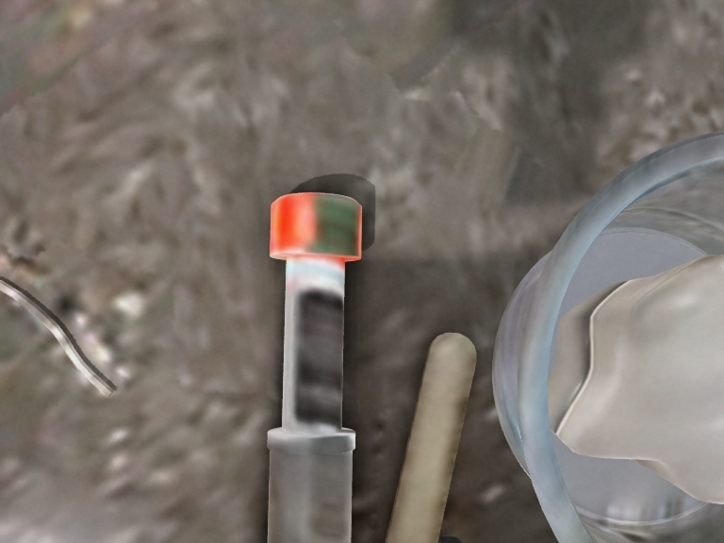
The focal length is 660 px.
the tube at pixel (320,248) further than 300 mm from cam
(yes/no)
no
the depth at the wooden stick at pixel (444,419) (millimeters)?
about 153 mm
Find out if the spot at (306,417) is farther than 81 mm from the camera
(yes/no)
yes
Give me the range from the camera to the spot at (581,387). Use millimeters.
about 135 mm
